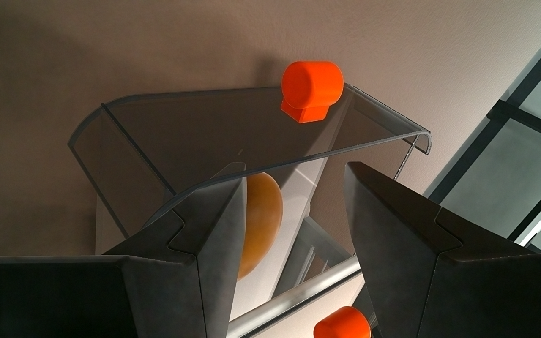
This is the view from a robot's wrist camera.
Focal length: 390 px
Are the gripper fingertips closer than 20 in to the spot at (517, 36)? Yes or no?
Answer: yes
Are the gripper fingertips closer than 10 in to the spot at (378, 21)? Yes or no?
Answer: yes
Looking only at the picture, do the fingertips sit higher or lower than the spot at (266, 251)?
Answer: higher
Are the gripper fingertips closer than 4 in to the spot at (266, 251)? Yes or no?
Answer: yes
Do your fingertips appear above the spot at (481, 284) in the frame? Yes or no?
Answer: yes
